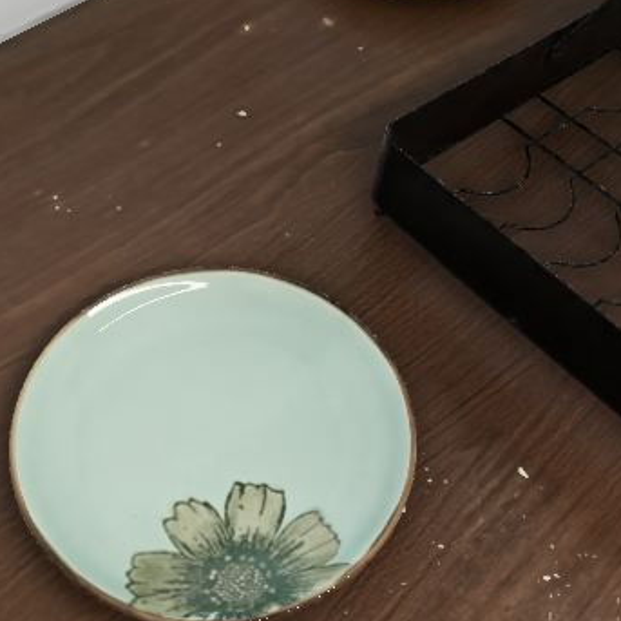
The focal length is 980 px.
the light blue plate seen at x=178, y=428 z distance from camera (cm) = 50
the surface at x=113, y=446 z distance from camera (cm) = 50
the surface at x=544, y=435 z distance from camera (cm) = 52
